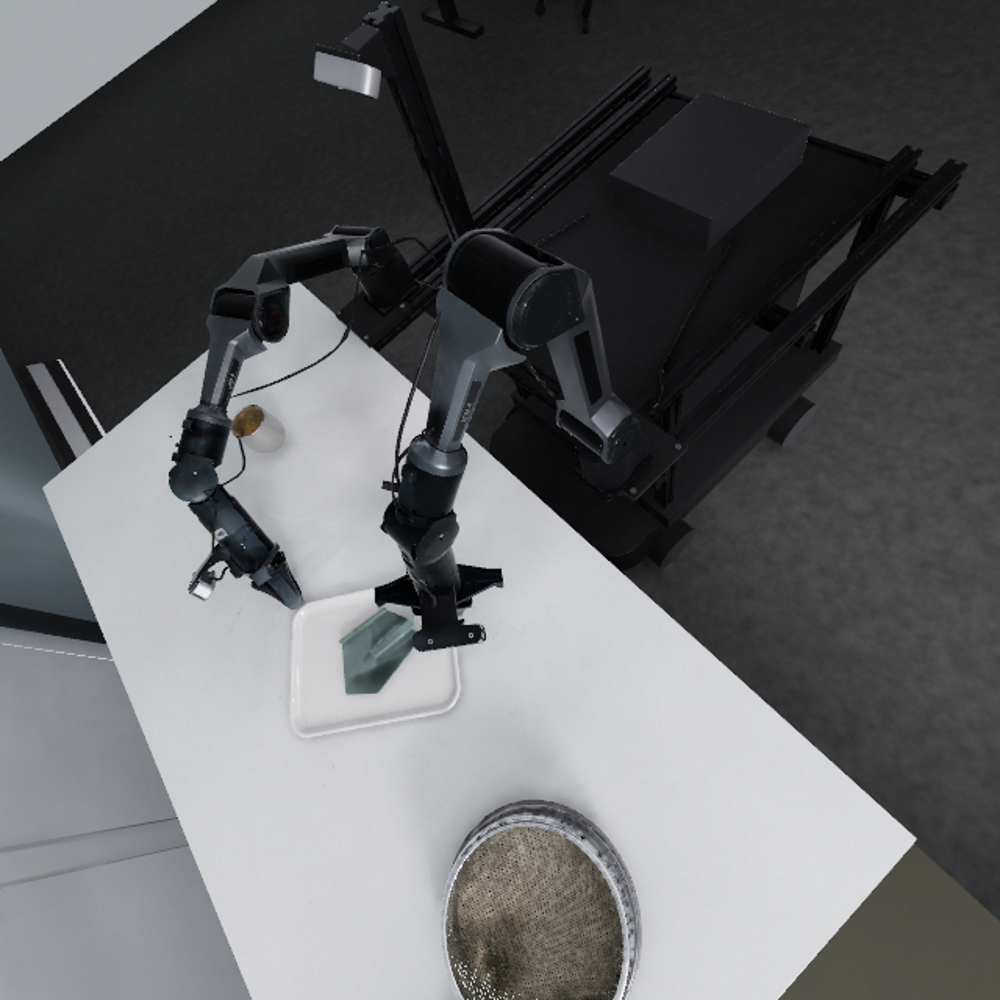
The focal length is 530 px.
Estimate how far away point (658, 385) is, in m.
0.839
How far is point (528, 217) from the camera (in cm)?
110.6
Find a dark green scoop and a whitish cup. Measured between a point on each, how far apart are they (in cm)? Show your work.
Dark green scoop: pixel (389, 642), depth ~ 76.4 cm
Whitish cup: pixel (261, 442), depth ~ 93.9 cm
Gap in the image plane ~ 40.5 cm
Depth gap = 93.9 - 76.4 = 17.5 cm
Distance = sqrt(gap in the image plane**2 + depth gap**2) = sqrt(40.5**2 + 17.5**2) = 44.1 cm
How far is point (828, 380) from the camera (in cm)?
156.5
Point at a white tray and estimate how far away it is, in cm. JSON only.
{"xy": [319, 638], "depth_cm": 81.1}
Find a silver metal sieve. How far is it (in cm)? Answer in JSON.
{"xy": [630, 961], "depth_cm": 50.6}
